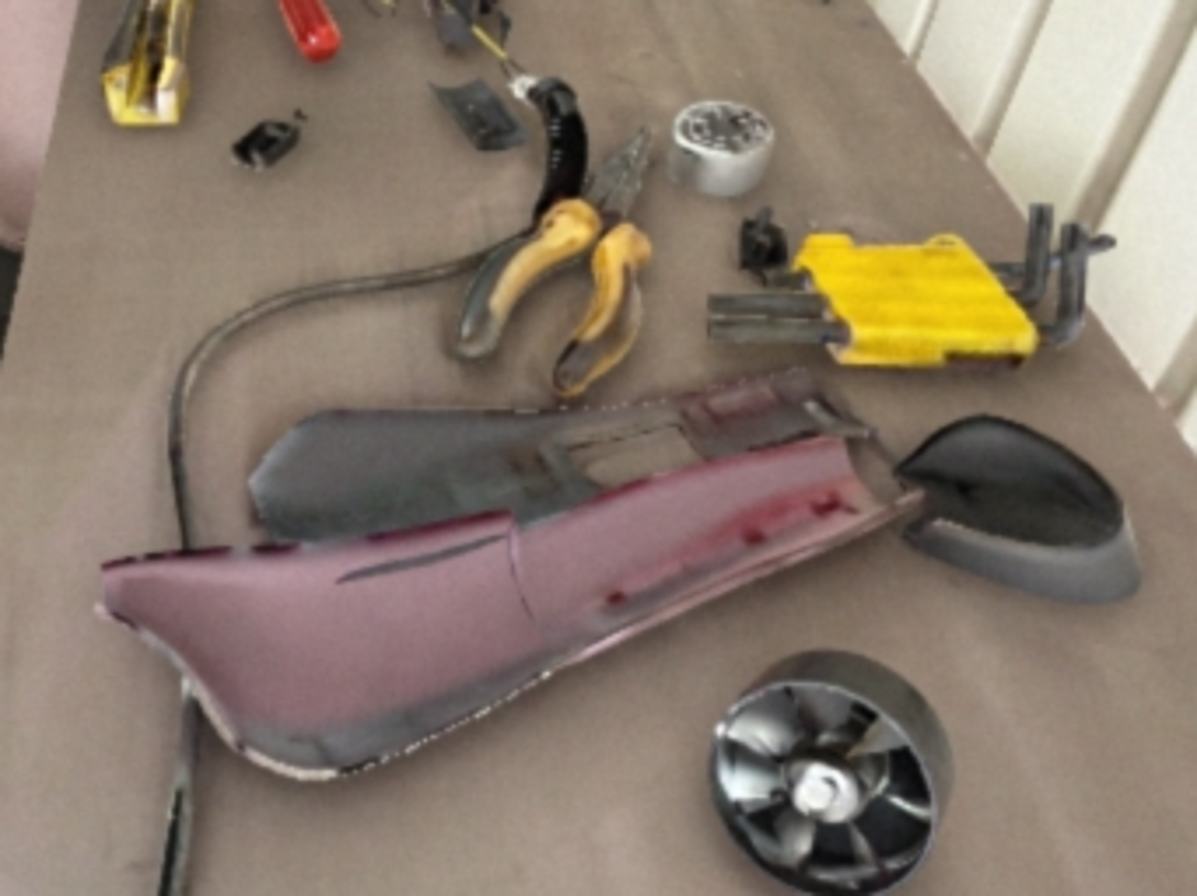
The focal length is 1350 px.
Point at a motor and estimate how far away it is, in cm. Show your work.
Location: (869, 764)
Endpoints: (751, 860), (918, 693)
Size in pixels = √((918 - 751)² + (860 - 693)²) = 236 px
Actual size ≈ 5.8 cm
Depth = focal length · actual size / size in pixels = 1350 · 5.8 / 236 = 33.2 cm
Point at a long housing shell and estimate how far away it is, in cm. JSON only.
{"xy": [351, 698], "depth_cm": 36.8}
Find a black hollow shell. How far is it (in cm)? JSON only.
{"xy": [1016, 477], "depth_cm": 44.5}
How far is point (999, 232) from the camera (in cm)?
55.3
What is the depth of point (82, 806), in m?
0.343
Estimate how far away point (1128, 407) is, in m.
0.475
